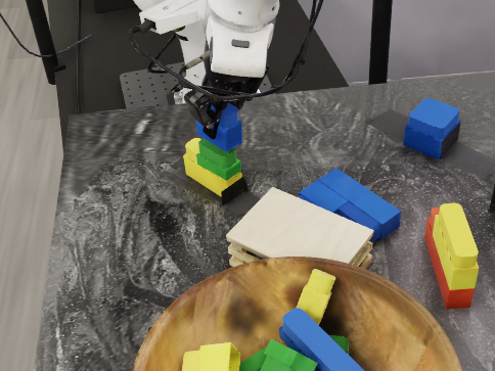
- the yellow toy brick seen at (x=462, y=253) longest visible dimension: 10.9 centimetres
- camera proximity the yellow toy brick seen at (x=462, y=253) vs the blue brick seen at (x=228, y=125): The yellow toy brick
- spatial distance the blue toy brick seen at (x=431, y=118) to the blue brick seen at (x=228, y=125): 32.5 centimetres
